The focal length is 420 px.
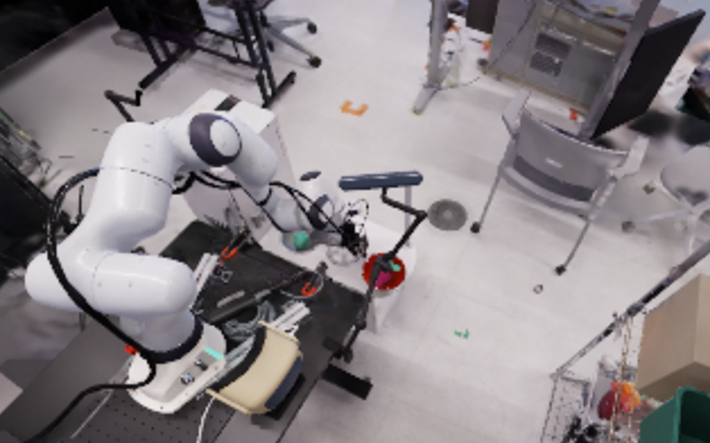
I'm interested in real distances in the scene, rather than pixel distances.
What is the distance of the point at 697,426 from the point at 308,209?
117.6cm

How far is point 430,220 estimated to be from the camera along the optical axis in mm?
2285

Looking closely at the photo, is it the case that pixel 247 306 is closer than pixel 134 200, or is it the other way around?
pixel 134 200

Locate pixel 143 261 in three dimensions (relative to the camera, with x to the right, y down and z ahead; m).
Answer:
(-0.334, 0.086, 0.821)

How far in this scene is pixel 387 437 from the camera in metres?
1.620

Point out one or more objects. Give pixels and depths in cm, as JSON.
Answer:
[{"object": "beige curved box", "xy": [267, 349], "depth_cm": 99.5}]

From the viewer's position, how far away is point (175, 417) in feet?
3.463

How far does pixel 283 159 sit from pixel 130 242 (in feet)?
2.862

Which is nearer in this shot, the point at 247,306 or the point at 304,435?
the point at 247,306

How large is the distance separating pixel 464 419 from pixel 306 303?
94.5 centimetres

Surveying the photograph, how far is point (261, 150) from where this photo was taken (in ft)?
3.659

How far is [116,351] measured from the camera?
46.93 inches

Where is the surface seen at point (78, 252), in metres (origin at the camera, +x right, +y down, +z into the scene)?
(-0.430, 0.071, 0.828)

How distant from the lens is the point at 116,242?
87.4 cm

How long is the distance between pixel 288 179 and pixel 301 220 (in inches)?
20.94

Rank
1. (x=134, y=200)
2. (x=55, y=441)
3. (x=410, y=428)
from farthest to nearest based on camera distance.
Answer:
(x=410, y=428) > (x=55, y=441) > (x=134, y=200)

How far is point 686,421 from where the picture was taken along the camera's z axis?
80.3cm

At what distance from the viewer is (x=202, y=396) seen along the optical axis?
1067 mm
